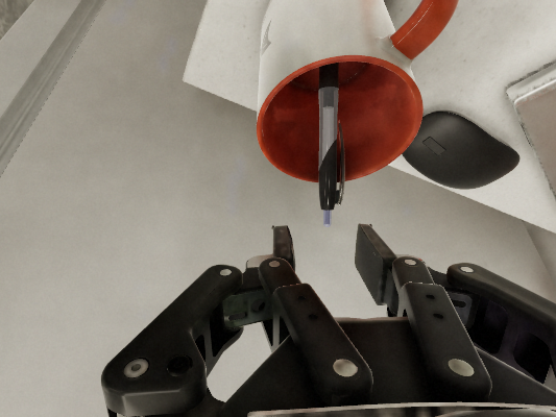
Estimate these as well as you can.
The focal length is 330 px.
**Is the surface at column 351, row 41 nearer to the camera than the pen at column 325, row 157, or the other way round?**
surface at column 351, row 41

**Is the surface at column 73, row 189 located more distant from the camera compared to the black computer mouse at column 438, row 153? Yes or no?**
No

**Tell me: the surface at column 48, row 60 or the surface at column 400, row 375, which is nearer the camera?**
surface at column 400, row 375

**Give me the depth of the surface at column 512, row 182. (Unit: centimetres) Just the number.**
35.8

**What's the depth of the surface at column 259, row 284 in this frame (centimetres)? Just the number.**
12.2

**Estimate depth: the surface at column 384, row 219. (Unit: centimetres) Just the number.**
40.0

